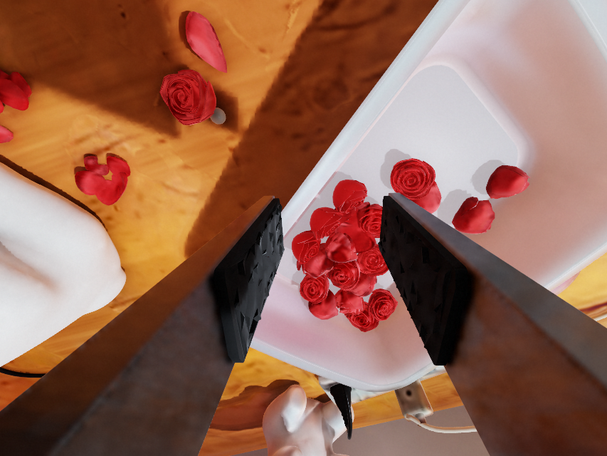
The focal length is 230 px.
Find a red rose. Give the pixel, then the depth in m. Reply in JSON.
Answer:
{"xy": [312, 289], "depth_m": 0.235}

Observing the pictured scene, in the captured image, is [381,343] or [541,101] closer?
[541,101]

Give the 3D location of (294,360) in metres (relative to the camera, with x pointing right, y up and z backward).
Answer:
(-0.007, -0.120, -0.210)

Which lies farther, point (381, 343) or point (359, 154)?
point (381, 343)

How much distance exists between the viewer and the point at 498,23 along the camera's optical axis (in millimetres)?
122

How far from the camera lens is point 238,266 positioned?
0.153 ft

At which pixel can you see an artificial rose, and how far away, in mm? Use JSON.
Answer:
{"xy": [343, 197], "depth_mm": 180}

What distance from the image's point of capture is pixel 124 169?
0.192 metres

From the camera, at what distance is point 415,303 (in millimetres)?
53

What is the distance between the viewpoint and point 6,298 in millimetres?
143

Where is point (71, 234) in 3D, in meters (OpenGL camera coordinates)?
(-0.171, -0.005, -0.183)

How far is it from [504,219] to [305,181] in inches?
7.67

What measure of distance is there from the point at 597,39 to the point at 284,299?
262 mm

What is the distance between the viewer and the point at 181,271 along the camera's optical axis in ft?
0.131

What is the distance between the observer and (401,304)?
0.822 feet

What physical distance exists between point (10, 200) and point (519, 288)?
26.6 centimetres

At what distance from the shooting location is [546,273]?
175mm

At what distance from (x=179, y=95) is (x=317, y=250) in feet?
0.500

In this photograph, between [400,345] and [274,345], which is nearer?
[274,345]
